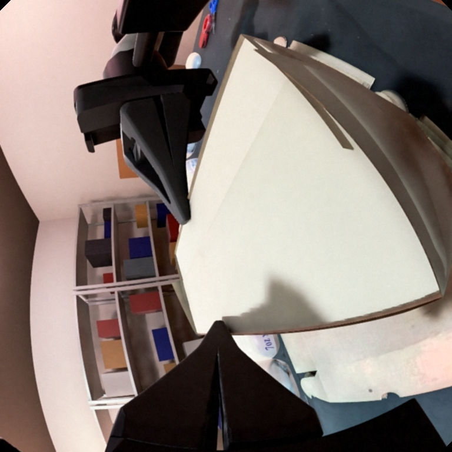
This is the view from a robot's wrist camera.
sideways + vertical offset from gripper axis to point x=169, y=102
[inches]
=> 1.1 in to the left / 4.8 in up
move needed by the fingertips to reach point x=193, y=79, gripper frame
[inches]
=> 0.7 in to the left / 5.9 in up / 2.6 in forward
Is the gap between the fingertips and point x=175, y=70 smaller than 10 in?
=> Yes
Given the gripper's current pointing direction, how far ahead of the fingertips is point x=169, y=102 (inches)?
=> 1.5 in
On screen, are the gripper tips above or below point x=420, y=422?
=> Above
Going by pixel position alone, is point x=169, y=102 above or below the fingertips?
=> Above
